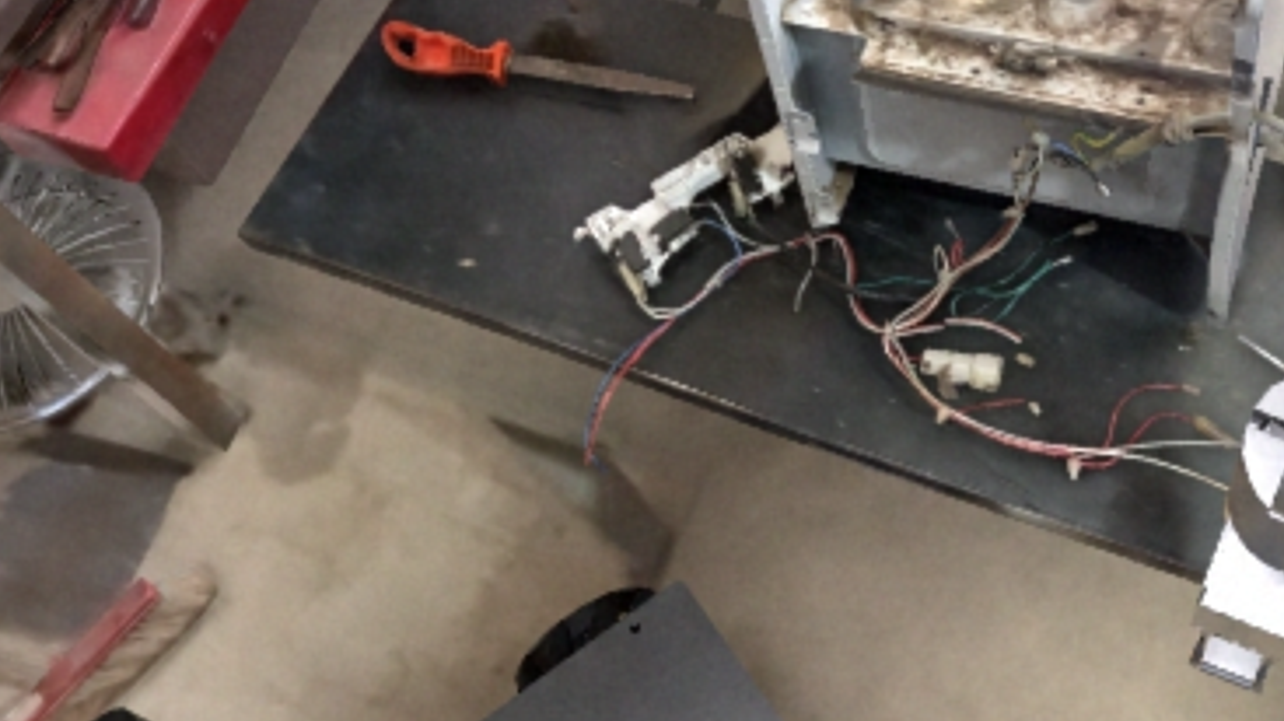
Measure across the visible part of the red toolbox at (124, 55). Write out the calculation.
Real size ≈ 23.0 cm
Opposite edges: (25, 19), (199, 83)
Size in pixels = √((199 − 25)² + (83 − 19)²) = 185 px
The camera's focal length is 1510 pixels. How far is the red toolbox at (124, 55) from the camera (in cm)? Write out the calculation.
Distance = focal length × real size ÷ size in pixels = 1510 × 23.0 ÷ 185 = 187.7 cm
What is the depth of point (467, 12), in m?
1.125
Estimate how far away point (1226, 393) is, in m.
0.908
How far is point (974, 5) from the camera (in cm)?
79.9
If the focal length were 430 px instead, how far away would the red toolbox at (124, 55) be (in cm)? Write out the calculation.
Distance = focal length × real size ÷ size in pixels = 430 × 23.0 ÷ 185 = 53.5 cm
